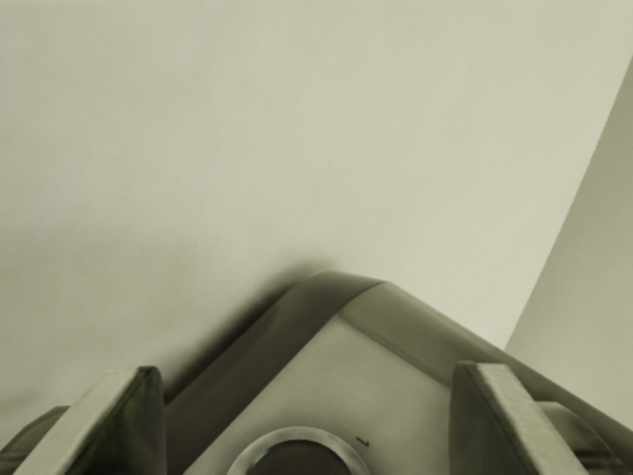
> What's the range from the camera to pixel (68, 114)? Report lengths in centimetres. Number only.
8.9
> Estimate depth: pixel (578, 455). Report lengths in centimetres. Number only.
6.3
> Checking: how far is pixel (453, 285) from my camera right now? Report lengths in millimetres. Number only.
309
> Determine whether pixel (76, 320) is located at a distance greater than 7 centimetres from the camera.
yes
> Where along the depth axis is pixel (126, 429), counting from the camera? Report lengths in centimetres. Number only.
6.7
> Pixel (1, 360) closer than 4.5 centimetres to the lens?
no
